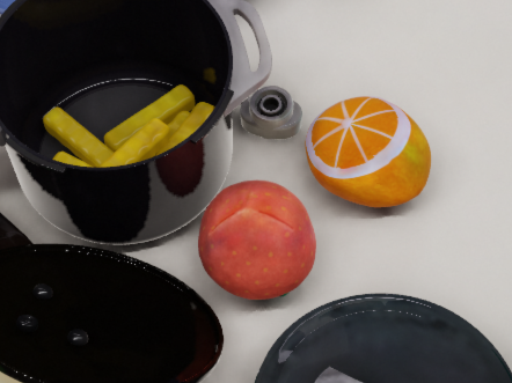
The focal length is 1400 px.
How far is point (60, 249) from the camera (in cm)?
66.4
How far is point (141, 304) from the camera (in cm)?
63.6
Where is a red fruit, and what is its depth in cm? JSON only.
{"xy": [255, 231], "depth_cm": 61.4}
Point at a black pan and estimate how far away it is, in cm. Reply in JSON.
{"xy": [80, 295], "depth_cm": 63.7}
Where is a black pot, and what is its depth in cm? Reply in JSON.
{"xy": [123, 39], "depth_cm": 71.0}
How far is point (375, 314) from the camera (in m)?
0.606
